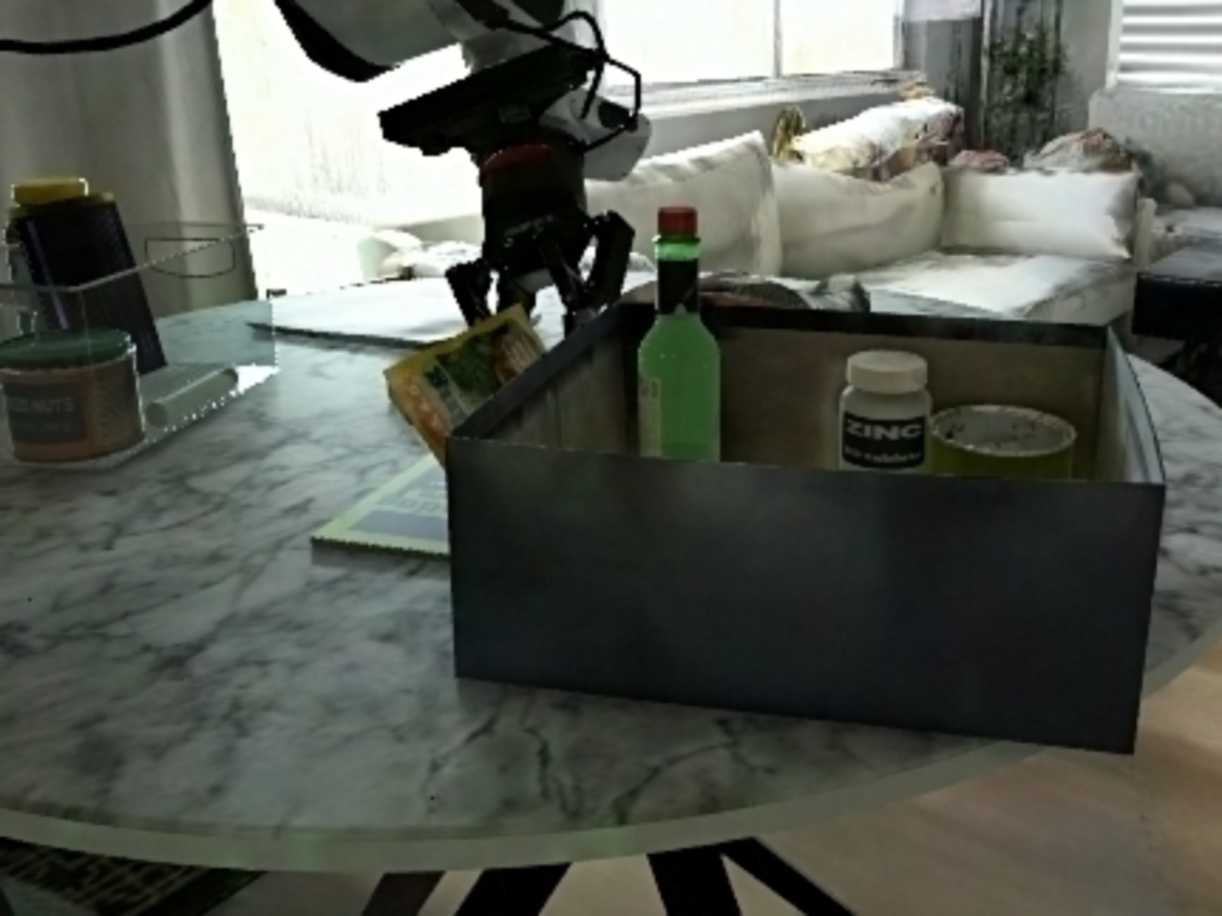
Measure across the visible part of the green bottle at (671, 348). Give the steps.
Physical size ≈ 4.8 cm
Edges: (638, 348), (719, 348)
Size in pixels = 719 - 638 = 81 px
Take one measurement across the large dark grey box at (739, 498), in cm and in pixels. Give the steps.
Physical size ≈ 30.0 cm
Edges: (445, 465), (1158, 545)
Size in pixels = sqrt((1158 - 445)^2 + (545 - 465)^2) = 717 px
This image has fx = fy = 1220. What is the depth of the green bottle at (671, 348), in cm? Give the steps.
Depth = focal length * physical size / size in pixels = 1220 * 4.8 / 81 = 72.3 cm
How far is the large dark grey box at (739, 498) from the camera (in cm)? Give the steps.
Depth = focal length * physical size / size in pixels = 1220 * 30.0 / 717 = 51.0 cm
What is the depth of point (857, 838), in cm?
160.3
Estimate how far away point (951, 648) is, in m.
0.506
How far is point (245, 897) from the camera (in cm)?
149.7
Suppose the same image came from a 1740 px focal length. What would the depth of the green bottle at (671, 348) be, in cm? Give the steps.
Depth = focal length * physical size / size in pixels = 1740 * 4.8 / 81 = 103.1 cm
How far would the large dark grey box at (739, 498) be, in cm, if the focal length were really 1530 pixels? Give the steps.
Depth = focal length * physical size / size in pixels = 1530 * 30.0 / 717 = 64.0 cm
